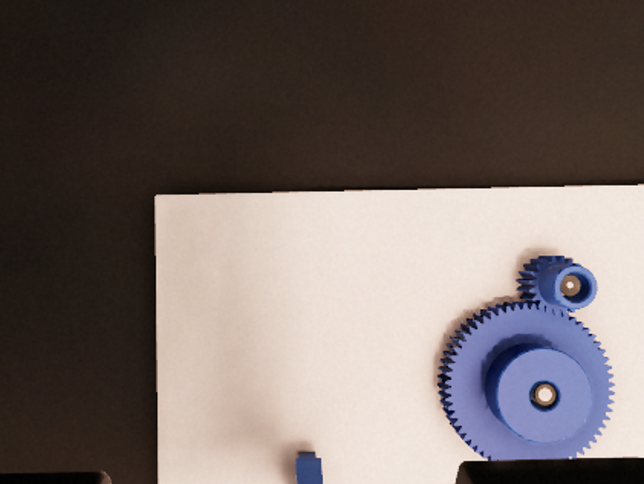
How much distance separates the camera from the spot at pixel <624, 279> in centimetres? ~20.3 centimeters
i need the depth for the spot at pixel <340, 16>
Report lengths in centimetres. ~20.0 centimeters
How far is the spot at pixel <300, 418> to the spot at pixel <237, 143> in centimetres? ~11.4 centimeters
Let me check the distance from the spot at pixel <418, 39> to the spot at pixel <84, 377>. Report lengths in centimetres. ~19.5 centimeters
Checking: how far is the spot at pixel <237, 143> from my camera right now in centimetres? ~20.0 centimeters
